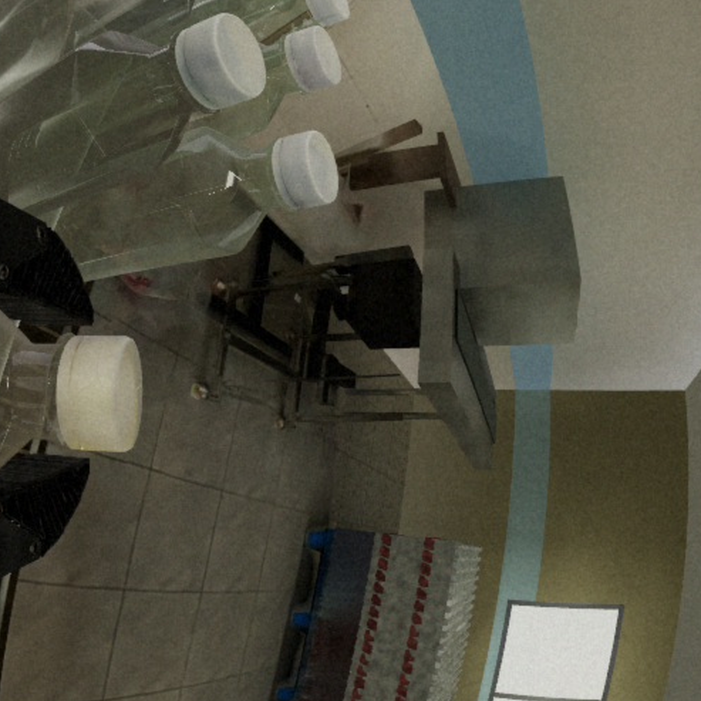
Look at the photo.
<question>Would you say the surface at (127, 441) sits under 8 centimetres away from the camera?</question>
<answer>no</answer>
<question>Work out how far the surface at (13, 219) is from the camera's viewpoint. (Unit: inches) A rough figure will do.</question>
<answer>5 inches</answer>
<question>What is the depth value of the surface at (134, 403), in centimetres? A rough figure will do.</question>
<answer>12 centimetres</answer>
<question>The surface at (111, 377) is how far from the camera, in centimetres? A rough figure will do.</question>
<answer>10 centimetres</answer>
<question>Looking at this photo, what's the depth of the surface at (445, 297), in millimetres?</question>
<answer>1497 millimetres</answer>
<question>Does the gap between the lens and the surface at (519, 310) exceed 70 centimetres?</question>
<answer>yes</answer>
